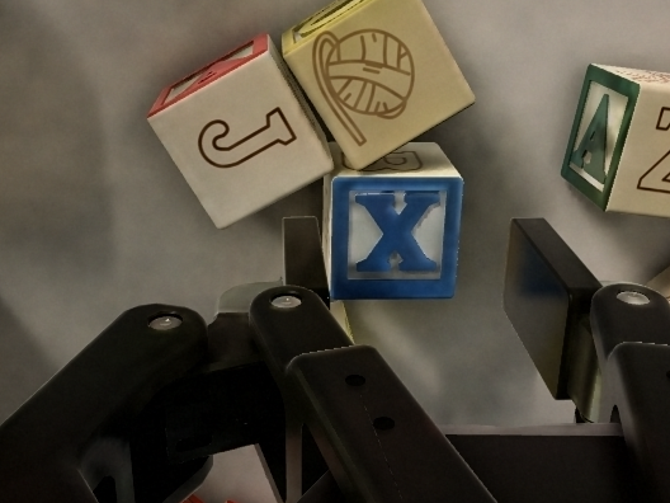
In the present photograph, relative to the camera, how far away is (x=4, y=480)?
84 mm

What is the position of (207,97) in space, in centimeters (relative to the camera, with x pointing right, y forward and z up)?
(-2.7, 16.7, 3.2)

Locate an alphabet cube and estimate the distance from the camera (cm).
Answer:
(357, 57), 16.7 cm

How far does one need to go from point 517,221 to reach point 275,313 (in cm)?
6.7

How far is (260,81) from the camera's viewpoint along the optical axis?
0.547 ft

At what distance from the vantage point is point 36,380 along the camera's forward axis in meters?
0.22

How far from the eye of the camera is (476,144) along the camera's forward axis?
0.21 metres

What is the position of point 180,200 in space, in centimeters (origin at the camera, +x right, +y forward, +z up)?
(-4.0, 20.7, 1.3)

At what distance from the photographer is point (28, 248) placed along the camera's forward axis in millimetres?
209

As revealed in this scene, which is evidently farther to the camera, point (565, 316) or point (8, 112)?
point (8, 112)

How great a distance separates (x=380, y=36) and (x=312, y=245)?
4.8 centimetres

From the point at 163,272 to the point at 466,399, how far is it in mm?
95

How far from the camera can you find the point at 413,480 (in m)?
0.08

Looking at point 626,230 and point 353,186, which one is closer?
point 353,186

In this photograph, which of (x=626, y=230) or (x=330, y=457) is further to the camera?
(x=626, y=230)

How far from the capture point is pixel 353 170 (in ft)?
0.59

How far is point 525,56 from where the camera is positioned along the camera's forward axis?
200 millimetres

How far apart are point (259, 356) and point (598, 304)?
0.05 metres
